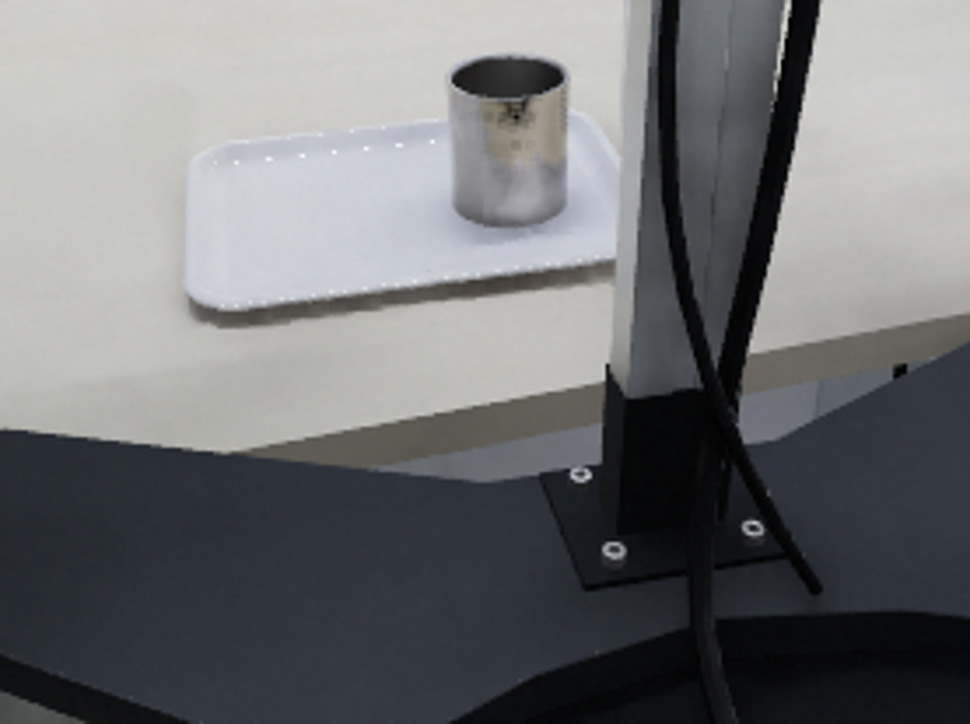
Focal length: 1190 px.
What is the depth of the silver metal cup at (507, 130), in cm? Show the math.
True size ~ 10.5 cm
Edges: (507, 53), (507, 227)
Apparent size = 227 - 53 = 174 px
Depth = focal length * true size / apparent size = 1190 * 10.5 / 174 = 71.8 cm
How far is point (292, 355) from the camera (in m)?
0.58
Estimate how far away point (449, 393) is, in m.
0.55
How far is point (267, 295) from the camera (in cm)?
61.0
